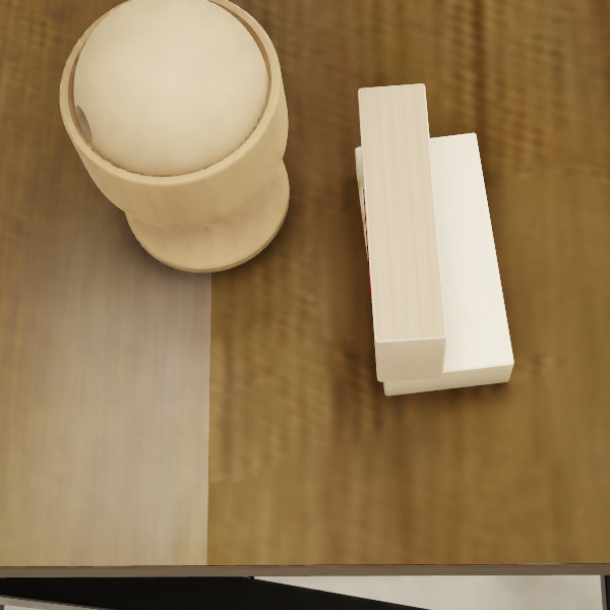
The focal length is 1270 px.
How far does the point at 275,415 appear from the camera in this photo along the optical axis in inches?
12.04

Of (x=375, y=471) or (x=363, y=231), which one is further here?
(x=363, y=231)

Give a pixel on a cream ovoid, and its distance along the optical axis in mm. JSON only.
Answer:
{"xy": [181, 78], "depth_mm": 253}

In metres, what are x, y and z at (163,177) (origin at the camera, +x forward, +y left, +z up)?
(0.263, 0.029, 0.026)

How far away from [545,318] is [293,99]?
0.088 metres

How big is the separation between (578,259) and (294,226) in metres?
0.071

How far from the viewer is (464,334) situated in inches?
11.56

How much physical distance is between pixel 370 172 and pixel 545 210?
63 mm

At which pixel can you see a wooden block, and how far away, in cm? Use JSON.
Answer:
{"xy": [413, 354], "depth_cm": 27.2}

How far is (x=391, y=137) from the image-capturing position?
27.8 cm

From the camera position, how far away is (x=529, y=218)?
318 mm

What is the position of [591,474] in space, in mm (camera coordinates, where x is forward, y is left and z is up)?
(296, -67, -39)

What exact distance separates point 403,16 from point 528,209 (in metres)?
0.065

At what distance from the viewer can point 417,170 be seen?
275 mm

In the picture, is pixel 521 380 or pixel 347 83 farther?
pixel 347 83

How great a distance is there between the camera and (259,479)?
30.1 cm

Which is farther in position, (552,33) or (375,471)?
(552,33)

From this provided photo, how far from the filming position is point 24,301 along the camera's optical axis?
0.320 meters

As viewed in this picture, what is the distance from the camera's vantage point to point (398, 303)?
0.870 feet
